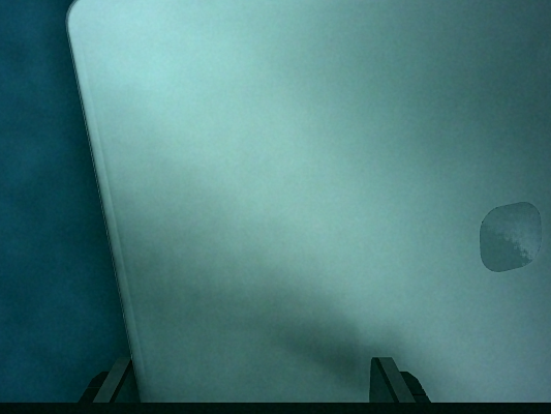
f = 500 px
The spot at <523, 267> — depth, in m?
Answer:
0.209 m
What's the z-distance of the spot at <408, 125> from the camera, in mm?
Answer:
184 mm
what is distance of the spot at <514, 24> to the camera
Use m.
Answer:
0.189 m
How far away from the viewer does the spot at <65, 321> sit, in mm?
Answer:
180 mm
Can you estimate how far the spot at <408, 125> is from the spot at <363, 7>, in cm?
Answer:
4.4 cm
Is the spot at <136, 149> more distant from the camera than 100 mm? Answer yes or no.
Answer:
yes
